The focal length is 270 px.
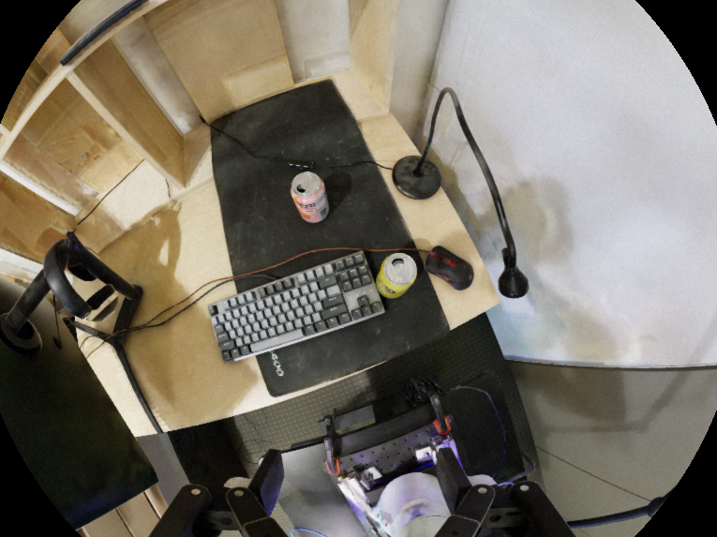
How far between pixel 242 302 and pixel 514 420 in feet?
4.838

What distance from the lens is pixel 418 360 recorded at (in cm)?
122.6

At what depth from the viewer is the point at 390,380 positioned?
1.203 meters

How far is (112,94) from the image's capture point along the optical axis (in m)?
0.282

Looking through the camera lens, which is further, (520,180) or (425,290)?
(520,180)

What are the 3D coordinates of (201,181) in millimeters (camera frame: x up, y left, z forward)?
(231, 415, 596)

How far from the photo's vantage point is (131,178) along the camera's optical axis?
615 mm

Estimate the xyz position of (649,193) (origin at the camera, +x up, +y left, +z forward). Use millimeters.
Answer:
(156, -610, 296)

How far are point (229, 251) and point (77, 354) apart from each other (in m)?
0.492

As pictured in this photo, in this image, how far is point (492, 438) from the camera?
0.488 m

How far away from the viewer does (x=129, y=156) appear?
0.574m

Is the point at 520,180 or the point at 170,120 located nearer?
the point at 170,120

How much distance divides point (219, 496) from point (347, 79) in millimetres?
919

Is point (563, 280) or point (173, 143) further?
point (563, 280)

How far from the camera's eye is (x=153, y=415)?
460 mm

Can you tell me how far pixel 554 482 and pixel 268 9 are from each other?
232.8 cm

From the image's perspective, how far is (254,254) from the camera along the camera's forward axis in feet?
1.839
